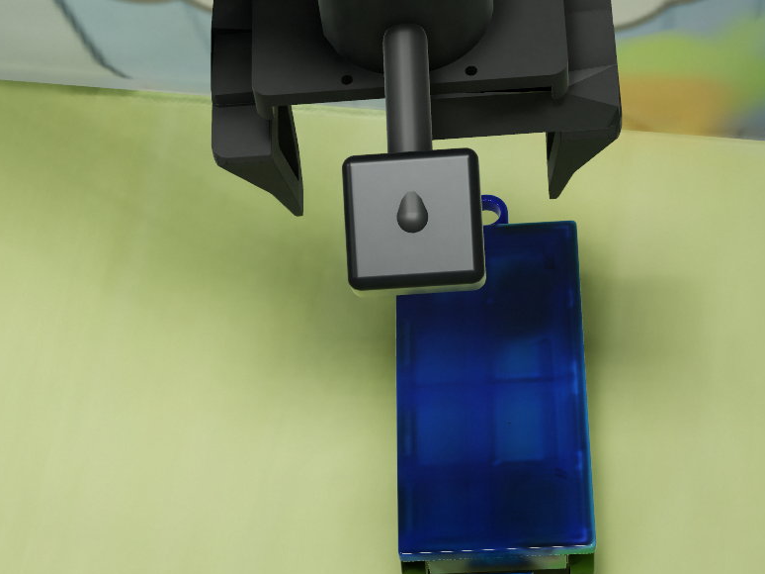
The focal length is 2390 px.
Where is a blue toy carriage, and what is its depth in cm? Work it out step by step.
Pixel: (491, 353)
Edges: (396, 392), (586, 384)
Size in the image = sqrt((586 - 396)^2 + (392 - 384)^2) = 190 px
Physical size ≈ 7.4 cm
Distance = focal length * physical size / size in the image = 2390 * 7.4 / 190 = 93.1 cm
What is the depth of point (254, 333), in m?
1.01
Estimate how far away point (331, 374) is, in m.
0.99
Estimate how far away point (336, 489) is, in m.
0.96
